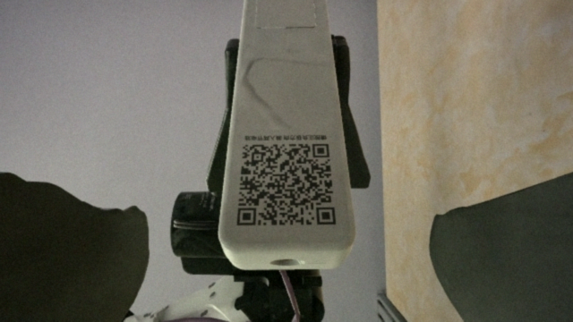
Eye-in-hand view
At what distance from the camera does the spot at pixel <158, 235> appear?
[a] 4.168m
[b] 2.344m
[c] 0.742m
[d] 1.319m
c

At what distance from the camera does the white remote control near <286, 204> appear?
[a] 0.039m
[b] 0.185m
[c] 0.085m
c

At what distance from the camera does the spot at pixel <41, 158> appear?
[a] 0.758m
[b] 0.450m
a

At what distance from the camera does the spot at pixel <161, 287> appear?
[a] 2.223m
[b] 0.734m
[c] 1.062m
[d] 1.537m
b

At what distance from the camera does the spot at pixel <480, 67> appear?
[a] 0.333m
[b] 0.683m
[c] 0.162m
a

